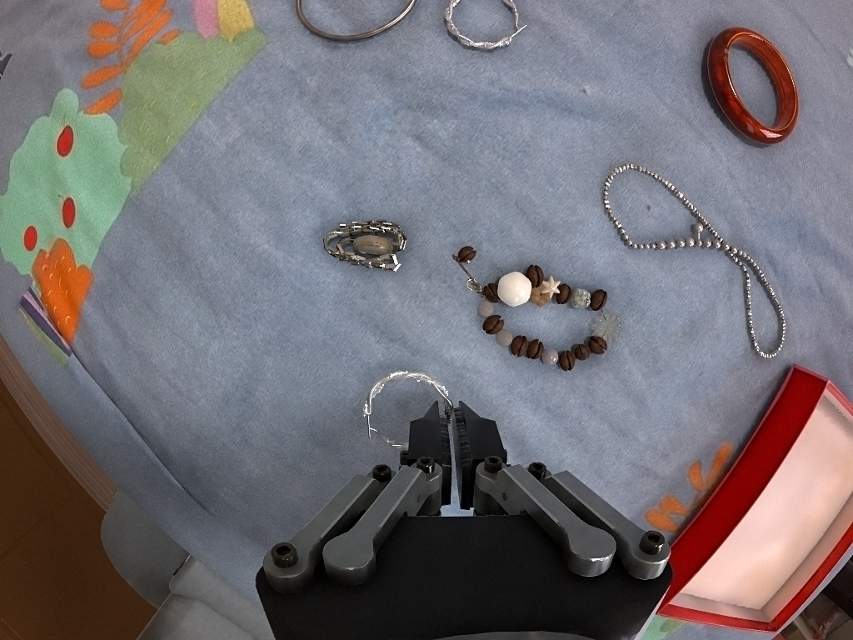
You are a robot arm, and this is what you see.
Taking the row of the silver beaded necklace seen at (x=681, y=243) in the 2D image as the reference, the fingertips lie below it.
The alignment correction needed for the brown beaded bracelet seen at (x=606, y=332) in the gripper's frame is 89 millimeters to the right and 23 millimeters up.
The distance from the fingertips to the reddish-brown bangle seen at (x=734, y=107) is 229 millimeters.
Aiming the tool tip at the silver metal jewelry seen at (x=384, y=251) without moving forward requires 31 millimeters to the left and 65 millimeters up.
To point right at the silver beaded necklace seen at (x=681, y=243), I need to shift 130 millimeters to the right and 75 millimeters up.
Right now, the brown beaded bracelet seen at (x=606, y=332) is 100 millimeters from the gripper tips.
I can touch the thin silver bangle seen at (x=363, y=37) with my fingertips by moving 43 millimeters to the left, 184 millimeters up and 47 millimeters forward.
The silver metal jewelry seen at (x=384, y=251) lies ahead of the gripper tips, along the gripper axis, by 43 millimeters.
